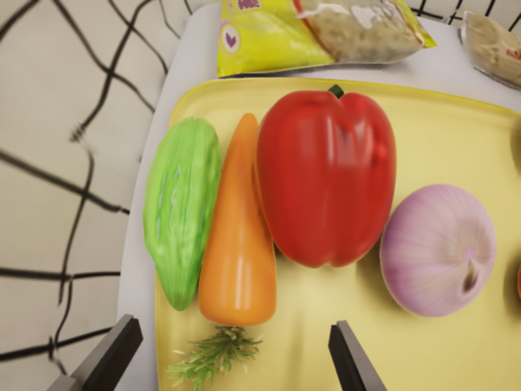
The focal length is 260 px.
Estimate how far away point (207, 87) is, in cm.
20.6
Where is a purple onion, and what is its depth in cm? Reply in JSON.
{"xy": [426, 234], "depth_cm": 11.2}
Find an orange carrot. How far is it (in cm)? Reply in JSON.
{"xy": [242, 290], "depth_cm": 13.0}
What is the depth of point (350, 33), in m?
0.18
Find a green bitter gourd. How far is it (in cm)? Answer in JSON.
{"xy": [193, 159], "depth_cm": 15.0}
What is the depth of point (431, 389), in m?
0.13
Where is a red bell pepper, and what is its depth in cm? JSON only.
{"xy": [303, 168], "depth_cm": 11.1}
